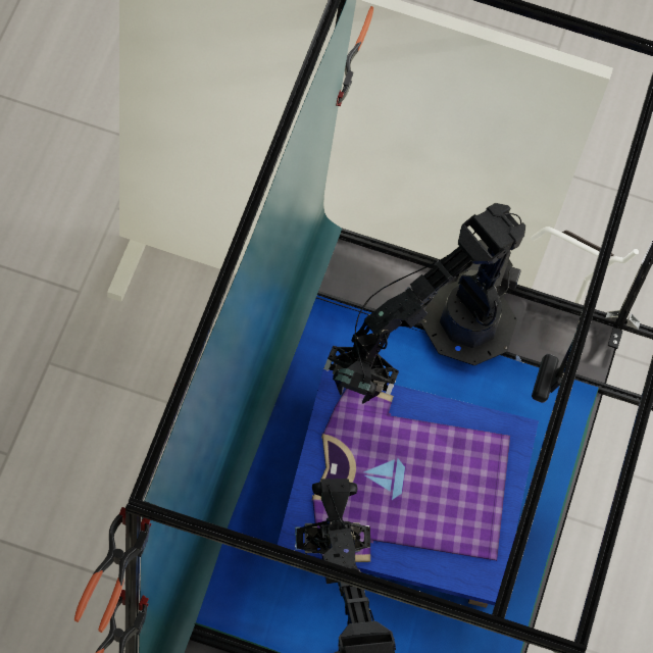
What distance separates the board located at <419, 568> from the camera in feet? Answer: ~14.0 ft
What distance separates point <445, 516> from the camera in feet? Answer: ~14.2 ft
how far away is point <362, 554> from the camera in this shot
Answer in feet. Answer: ~14.0 ft
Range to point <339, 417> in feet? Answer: ~14.5 ft
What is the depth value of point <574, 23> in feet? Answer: ~12.5 ft
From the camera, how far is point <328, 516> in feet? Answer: ~14.1 ft
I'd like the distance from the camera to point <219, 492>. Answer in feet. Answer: ~14.3 ft
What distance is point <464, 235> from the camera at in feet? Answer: ~13.9 ft
